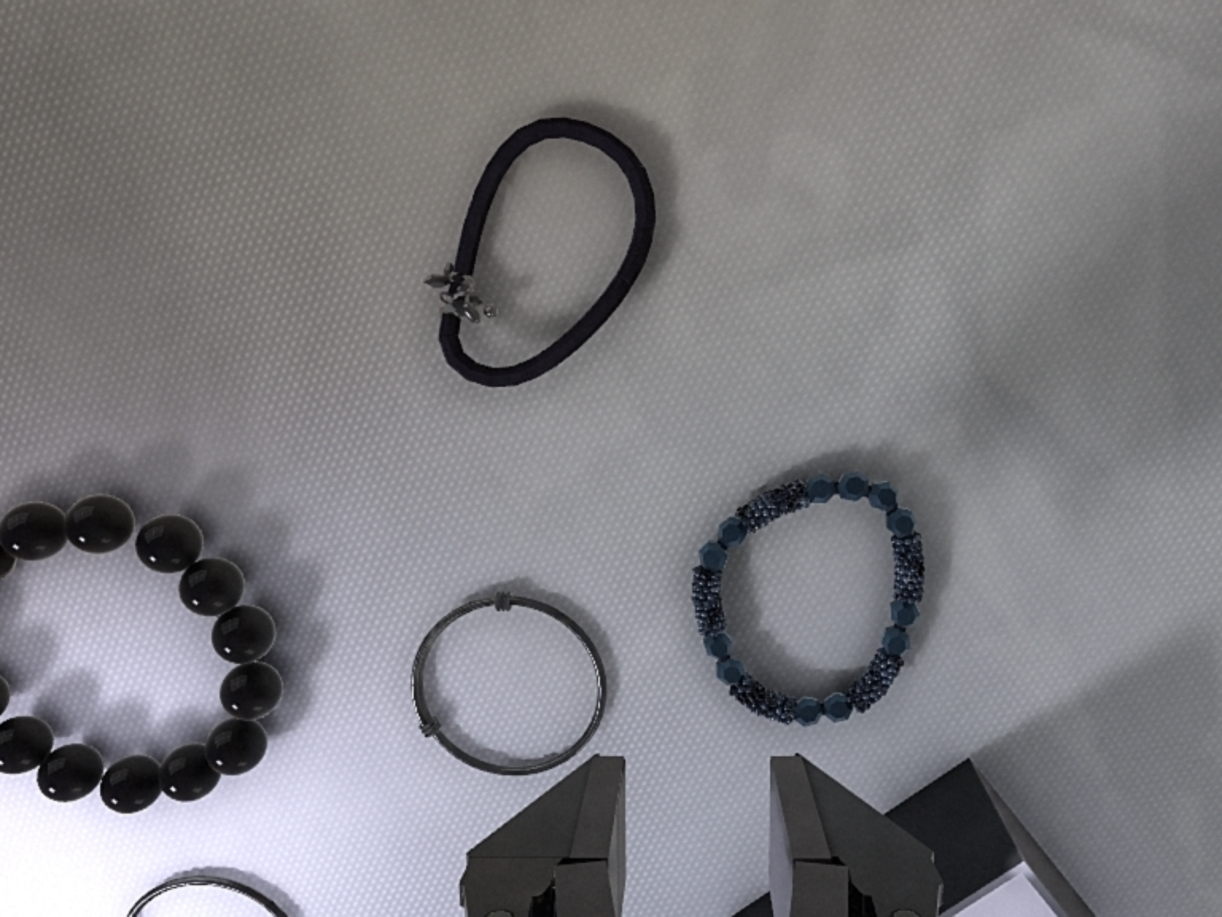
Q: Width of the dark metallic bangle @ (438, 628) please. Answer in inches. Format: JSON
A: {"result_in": 2.0}
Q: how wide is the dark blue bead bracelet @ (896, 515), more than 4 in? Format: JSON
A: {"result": false}
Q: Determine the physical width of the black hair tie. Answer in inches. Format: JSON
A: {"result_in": 1.6}
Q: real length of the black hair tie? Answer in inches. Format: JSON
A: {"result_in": 2.6}
